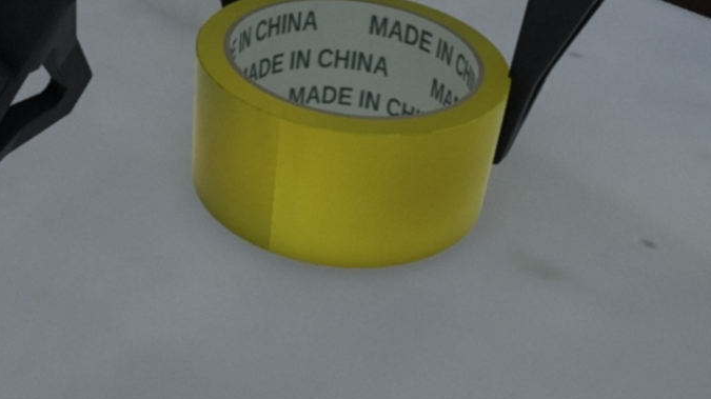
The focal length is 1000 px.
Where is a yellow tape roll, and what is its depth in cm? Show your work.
Pixel: (292, 111)
Opposite edges: (193, 121), (497, 135)
Size in pixels = √((497 - 193)² + (135 - 121)²) = 304 px
Real size ≈ 8.9 cm
Depth = focal length · real size / size in pixels = 1000 · 8.9 / 304 = 29.3 cm
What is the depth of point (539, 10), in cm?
28.5
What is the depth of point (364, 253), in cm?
28.9
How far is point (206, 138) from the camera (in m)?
0.29
